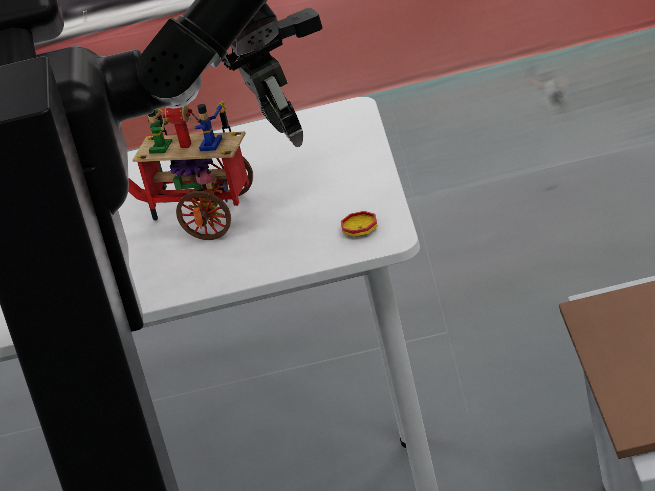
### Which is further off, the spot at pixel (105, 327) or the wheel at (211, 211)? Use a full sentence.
Seen from the camera, of the spot at pixel (105, 327) and the wheel at (211, 211) the further one is the wheel at (211, 211).

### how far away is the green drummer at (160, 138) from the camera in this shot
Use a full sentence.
From the lens, the green drummer at (160, 138) is about 3.9 m away.

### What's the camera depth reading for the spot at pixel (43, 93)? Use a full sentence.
In this image, the depth of the spot at pixel (43, 93) is roughly 3.0 m.

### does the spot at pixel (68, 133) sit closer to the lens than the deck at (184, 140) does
yep

